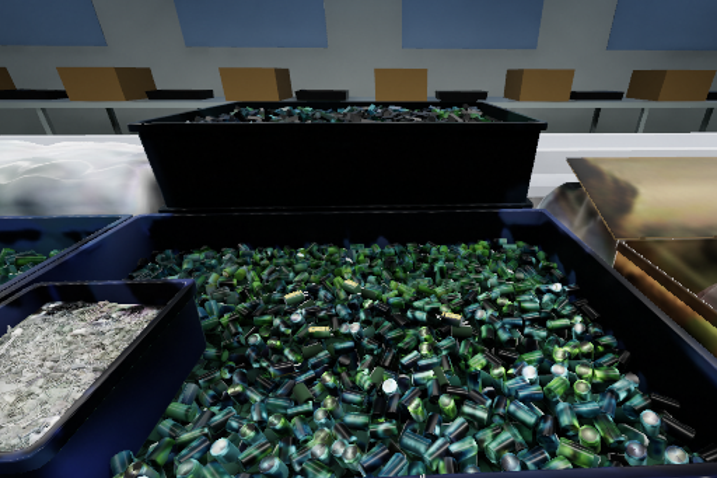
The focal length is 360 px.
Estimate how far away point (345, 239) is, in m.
0.359
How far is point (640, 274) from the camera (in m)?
0.251
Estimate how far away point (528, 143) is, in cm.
33.9
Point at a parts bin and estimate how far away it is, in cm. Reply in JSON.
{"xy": [206, 177], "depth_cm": 34.0}
